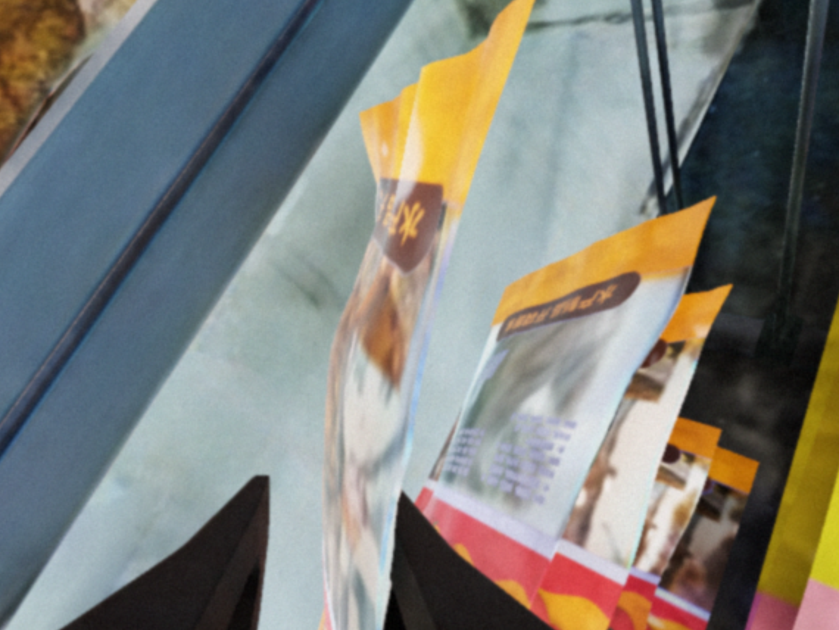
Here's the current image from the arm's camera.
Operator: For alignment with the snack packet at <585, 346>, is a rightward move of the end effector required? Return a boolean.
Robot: true
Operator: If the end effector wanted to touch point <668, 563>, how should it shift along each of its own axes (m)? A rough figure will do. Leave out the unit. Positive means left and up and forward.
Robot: -0.20, -0.20, 0.16
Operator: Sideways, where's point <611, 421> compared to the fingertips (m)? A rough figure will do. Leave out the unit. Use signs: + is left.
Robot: -0.07
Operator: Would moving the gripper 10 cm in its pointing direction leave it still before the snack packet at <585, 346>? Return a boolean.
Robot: false
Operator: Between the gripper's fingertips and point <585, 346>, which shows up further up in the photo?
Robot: point <585, 346>
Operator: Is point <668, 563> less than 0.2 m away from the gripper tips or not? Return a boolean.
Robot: false
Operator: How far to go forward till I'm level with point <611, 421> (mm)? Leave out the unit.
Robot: 28
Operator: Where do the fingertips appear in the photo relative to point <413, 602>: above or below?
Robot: above
